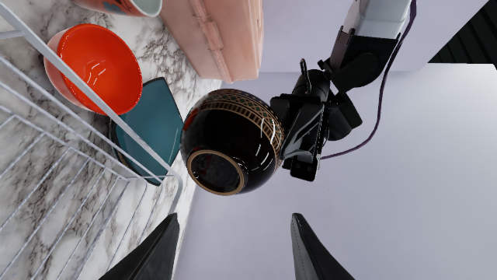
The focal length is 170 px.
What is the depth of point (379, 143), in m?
0.685
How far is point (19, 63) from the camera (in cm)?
19.0
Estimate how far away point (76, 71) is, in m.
0.236
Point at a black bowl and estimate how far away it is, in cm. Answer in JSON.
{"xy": [237, 161], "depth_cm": 13.5}
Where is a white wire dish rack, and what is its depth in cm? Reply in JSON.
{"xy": [8, 14], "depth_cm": 10.7}
